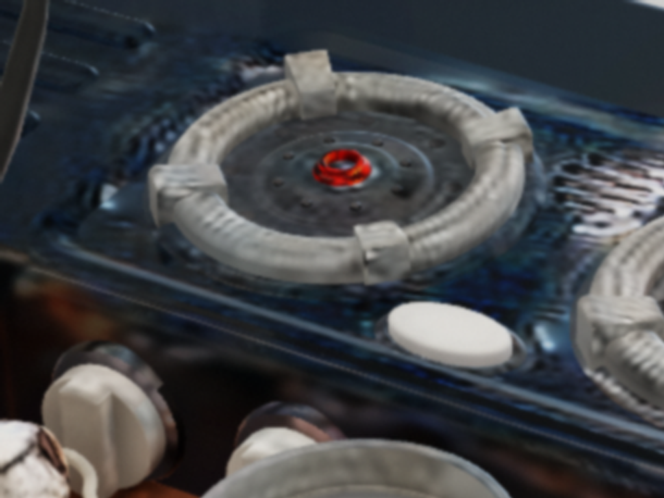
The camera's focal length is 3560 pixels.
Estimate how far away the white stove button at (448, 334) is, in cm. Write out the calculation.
Real size ~ 2.8 cm
Opposite edges: (388, 319), (512, 350)
Size in the image = sqrt((512 - 388)**2 + (350 - 319)**2) = 128 px
Depth = focal length * real size / size in the image = 3560 * 2.8 / 128 = 77.9 cm
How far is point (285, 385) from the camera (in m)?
0.75
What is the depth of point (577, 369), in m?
0.75
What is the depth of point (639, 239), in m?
0.77
